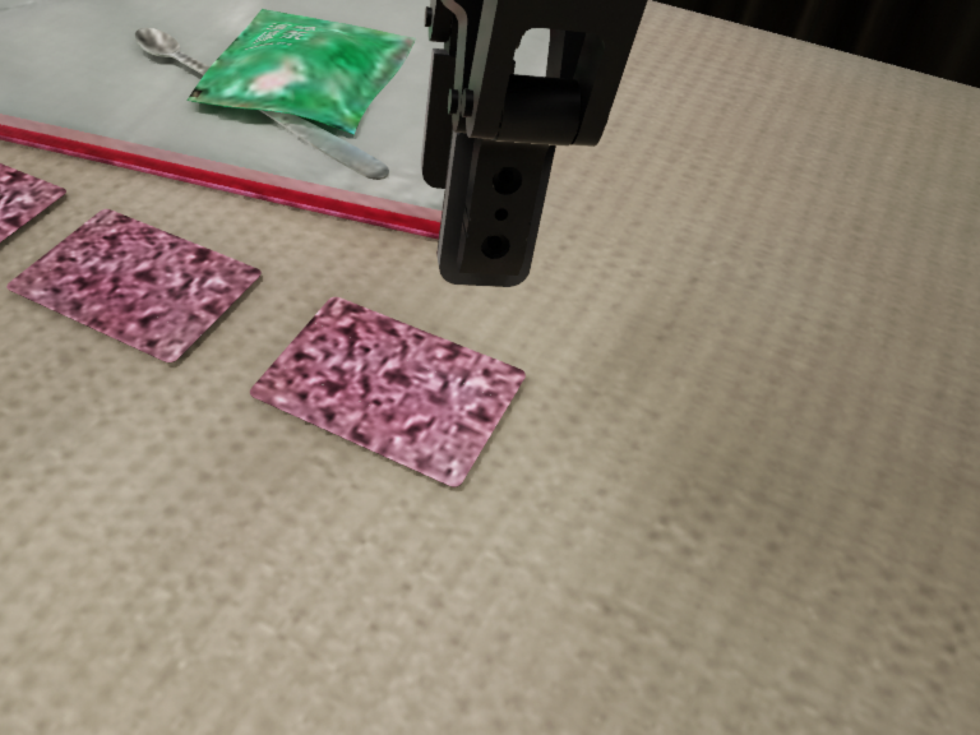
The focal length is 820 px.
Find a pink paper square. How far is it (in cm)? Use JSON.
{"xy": [373, 393], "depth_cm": 30.1}
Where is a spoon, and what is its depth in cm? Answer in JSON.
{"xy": [345, 153], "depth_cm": 39.1}
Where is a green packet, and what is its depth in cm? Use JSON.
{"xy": [303, 55], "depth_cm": 42.1}
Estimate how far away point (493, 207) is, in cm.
17.9
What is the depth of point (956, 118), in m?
0.431
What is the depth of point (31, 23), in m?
0.470
